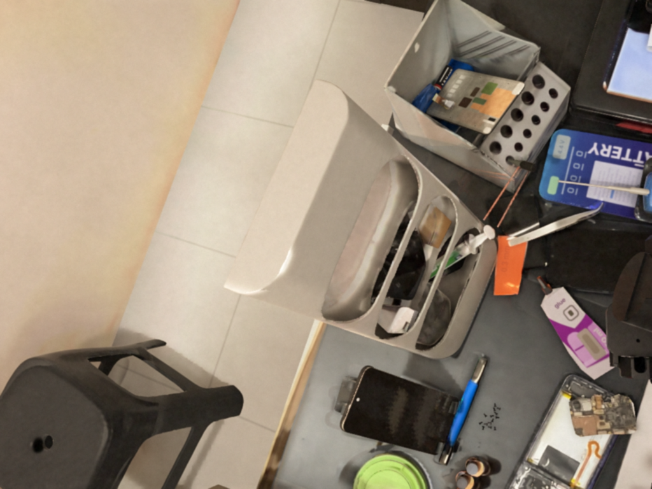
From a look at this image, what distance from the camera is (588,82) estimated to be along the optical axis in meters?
0.72

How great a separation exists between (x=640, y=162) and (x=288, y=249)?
1.659 feet

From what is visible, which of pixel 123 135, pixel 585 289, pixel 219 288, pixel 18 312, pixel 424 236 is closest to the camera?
pixel 424 236

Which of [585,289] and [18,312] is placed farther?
[18,312]

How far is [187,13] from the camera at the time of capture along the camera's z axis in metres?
1.63

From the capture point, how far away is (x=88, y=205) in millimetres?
1501

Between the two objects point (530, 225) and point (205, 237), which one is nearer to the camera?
point (530, 225)

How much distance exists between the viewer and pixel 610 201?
724 mm

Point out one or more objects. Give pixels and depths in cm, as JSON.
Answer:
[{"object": "purple glue tube", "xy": [577, 341], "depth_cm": 70.3}, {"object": "circuit board", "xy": [614, 420], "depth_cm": 67.9}, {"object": "blue screwdriver", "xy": [454, 428], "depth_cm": 72.8}, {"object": "organizer", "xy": [332, 254], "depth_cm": 48.0}, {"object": "phone housing", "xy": [578, 468], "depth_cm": 68.5}]

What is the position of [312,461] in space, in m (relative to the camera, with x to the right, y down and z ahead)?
(-0.018, 0.284, 0.785)

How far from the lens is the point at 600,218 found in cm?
73.3

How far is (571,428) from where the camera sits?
0.69 m

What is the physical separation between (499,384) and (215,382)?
106.1 centimetres

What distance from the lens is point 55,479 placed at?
120.9cm

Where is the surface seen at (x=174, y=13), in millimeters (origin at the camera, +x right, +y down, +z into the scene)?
(-400, -610, 1584)

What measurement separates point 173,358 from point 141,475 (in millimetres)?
331

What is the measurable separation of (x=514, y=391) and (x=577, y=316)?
4.65 inches

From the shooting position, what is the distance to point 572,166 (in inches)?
29.30
